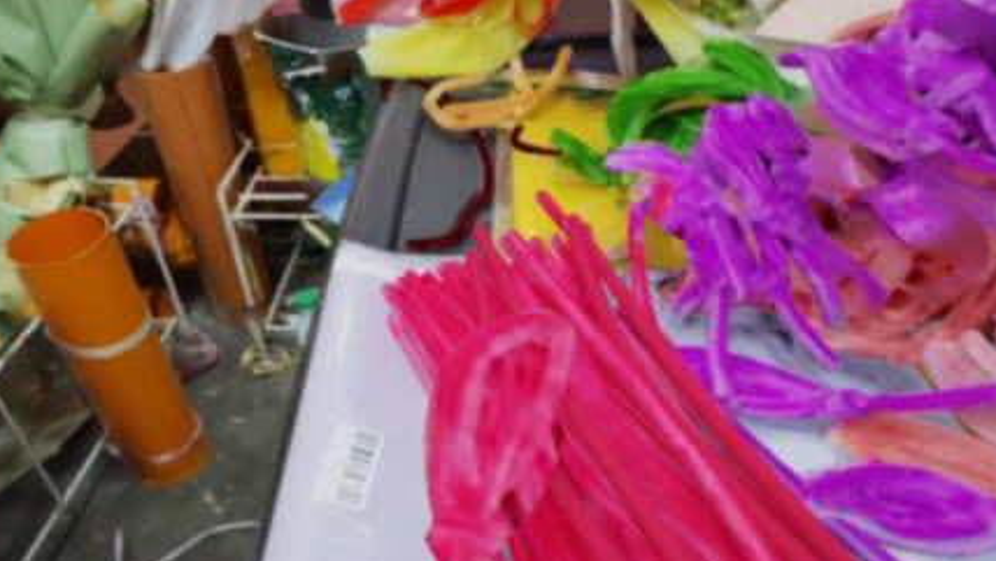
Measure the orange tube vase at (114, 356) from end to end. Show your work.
Physical size ≈ 36.1 cm
Opposite edges: (46, 214), (176, 483)
Size in pixels = √((176 − 46)² + (483 − 214)²) = 299 px
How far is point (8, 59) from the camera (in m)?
0.867
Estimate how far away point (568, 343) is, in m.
0.183
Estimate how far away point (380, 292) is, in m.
0.351
